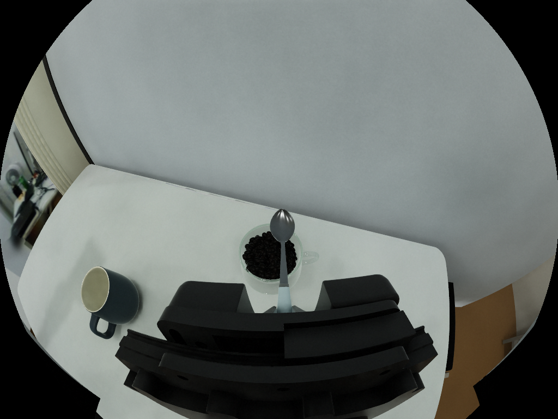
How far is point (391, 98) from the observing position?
18.9 cm

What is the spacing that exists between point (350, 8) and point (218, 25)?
166 mm

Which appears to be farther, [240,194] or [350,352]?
[240,194]

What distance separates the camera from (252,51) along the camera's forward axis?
0.623 feet

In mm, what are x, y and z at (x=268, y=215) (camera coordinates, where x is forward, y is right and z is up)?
(387, -20, -13)

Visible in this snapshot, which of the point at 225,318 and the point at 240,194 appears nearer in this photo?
the point at 225,318

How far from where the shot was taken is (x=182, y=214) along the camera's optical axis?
0.383m

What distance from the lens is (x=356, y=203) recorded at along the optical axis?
0.357m

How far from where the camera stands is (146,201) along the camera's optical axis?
0.401 meters

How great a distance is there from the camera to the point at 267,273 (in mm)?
256

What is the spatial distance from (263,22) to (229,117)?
16.1 centimetres

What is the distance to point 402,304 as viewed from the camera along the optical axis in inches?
10.74

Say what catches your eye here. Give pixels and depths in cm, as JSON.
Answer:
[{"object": "clear coffee cup", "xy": [258, 286], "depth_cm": 26.1}, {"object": "spoon", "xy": [285, 223], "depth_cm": 21.9}]

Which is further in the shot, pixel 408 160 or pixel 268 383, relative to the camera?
pixel 408 160

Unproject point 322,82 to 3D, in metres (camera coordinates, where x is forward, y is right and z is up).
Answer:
(0.205, 0.055, 0.161)

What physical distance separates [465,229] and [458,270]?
0.267 meters

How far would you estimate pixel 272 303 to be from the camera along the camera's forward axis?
284mm

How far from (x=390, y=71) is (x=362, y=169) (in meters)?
0.163
